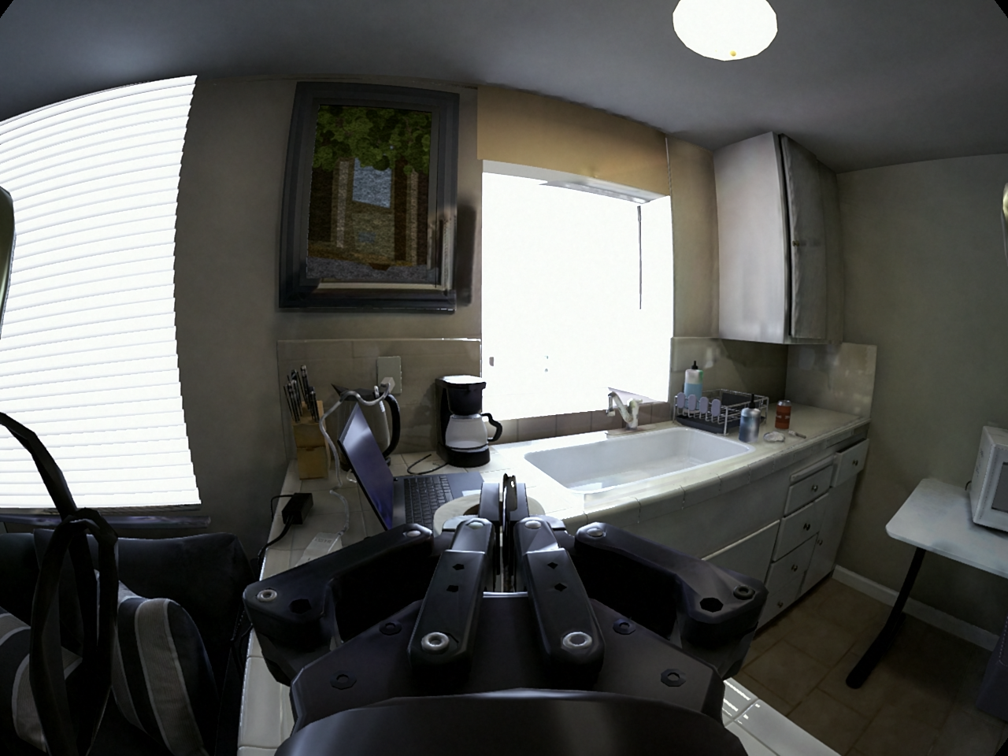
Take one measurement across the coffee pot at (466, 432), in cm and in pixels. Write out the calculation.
Real size: about 17.8 cm
Opposite edges: (445, 433), (502, 429)
Size in the image = sqrt((502 - 445)^2 + (433 - 429)^2) = 57 px
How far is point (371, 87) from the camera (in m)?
1.123
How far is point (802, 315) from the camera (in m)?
1.485
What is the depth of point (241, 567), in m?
0.923
